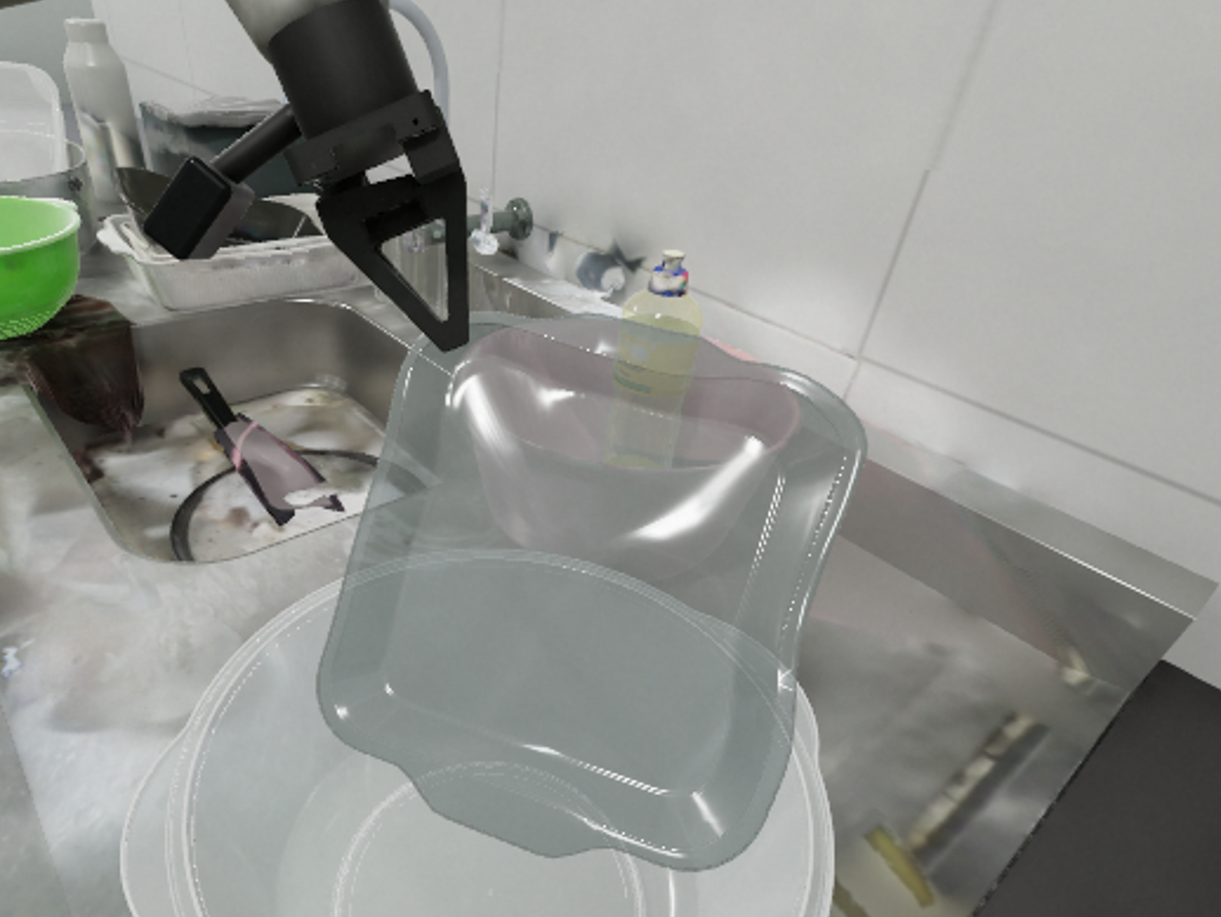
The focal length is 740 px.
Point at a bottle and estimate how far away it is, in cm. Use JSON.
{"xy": [95, 114], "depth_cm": 125.1}
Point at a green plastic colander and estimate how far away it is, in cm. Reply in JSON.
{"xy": [15, 262], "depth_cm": 80.3}
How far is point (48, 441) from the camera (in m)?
0.728
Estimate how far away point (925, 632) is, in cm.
59.9
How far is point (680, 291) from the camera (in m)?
0.592
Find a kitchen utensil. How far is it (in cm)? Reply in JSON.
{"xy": [255, 451], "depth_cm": 91.7}
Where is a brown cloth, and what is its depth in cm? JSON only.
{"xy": [86, 385], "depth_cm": 93.0}
